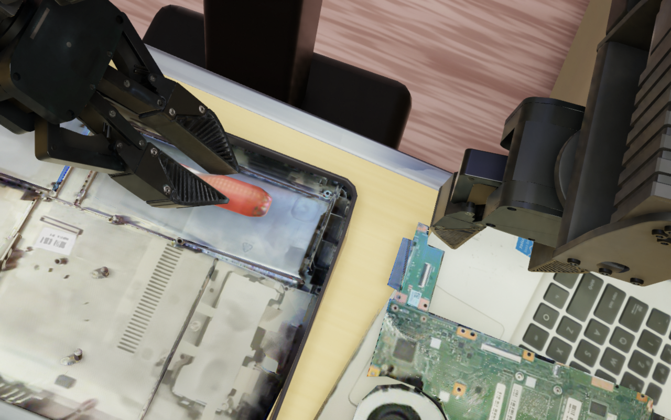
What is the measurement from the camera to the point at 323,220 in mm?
587

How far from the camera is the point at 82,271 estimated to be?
547mm

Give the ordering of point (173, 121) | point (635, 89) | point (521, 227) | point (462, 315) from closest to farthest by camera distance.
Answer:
1. point (635, 89)
2. point (521, 227)
3. point (173, 121)
4. point (462, 315)

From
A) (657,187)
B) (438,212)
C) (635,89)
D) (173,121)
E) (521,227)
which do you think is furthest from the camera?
(173,121)

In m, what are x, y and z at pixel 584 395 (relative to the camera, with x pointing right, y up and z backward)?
(0.177, -0.131, -0.549)

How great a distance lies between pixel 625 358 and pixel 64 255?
0.412 m

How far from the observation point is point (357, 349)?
547 millimetres

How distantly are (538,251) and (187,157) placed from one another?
10.71 inches

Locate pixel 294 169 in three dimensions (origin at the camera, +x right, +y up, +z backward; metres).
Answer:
(-0.032, 0.031, -0.600)

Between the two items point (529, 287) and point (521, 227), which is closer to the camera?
point (521, 227)

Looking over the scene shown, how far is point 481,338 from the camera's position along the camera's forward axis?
556 millimetres

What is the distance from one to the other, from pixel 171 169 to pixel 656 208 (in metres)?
0.327

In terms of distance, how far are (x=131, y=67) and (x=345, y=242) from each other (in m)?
0.200

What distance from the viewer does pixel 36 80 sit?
41.0 centimetres

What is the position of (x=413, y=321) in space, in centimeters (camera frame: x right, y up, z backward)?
(5.6, -7.9, -55.4)

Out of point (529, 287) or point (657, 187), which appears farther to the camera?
point (529, 287)

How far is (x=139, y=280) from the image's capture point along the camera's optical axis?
1.805ft

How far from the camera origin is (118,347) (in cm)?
52.9

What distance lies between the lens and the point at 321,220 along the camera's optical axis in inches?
23.10

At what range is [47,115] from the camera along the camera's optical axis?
0.420m

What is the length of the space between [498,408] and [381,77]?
1.166 m

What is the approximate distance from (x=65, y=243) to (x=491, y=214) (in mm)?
329

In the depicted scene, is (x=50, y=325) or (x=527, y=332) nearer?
(x=50, y=325)
